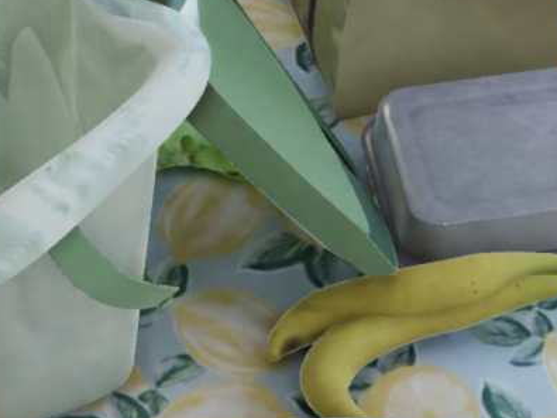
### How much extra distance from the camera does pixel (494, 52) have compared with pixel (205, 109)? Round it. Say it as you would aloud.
twenty-nine centimetres

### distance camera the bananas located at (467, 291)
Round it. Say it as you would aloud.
one hundred thirty-eight centimetres

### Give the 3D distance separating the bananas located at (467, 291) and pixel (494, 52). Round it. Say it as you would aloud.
twenty-five centimetres

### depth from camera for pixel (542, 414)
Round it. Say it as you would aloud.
one hundred thirty-eight centimetres

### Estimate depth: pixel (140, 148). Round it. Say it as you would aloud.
one hundred twenty-four centimetres

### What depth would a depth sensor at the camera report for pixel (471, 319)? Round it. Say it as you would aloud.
one hundred thirty-nine centimetres

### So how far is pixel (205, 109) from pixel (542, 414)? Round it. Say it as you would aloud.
twenty-nine centimetres

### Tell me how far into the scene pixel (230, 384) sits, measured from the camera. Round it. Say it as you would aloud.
one hundred forty-one centimetres

